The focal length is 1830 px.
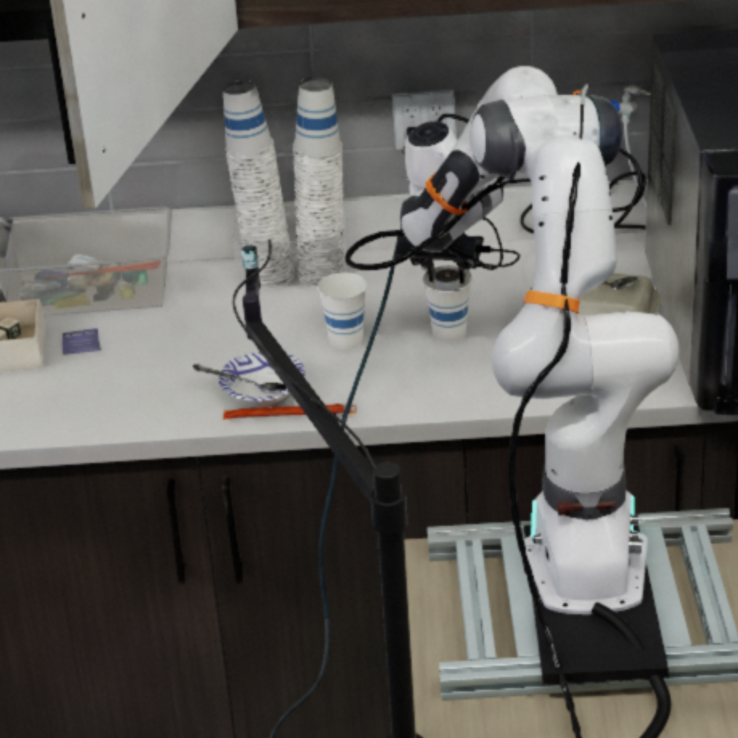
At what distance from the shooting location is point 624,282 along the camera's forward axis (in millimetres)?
3200

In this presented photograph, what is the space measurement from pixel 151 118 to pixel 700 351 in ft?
3.229

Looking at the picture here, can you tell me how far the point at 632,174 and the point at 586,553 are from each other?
1.101 metres

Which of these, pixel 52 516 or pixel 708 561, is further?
pixel 52 516

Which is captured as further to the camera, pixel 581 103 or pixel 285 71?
pixel 285 71

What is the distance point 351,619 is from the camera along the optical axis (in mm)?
3320

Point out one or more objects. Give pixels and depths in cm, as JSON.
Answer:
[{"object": "cabinet door", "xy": [142, 4], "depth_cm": 255.9}, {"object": "clear plastic bin", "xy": [148, 246], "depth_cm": 352.8}]

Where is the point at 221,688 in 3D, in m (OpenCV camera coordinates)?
(-0.273, 0.592, 3.402)

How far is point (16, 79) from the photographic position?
3355mm

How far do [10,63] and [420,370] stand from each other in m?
0.939

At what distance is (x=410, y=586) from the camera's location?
2.710 meters

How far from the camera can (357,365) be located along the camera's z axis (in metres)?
3.216

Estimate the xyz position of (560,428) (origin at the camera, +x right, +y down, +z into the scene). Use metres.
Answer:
(0.266, 0.083, 2.546)

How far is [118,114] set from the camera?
2519 mm

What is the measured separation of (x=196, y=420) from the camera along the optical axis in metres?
3.104

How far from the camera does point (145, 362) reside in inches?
128.50

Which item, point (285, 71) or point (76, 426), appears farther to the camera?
point (285, 71)

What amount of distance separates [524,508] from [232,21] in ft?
3.198
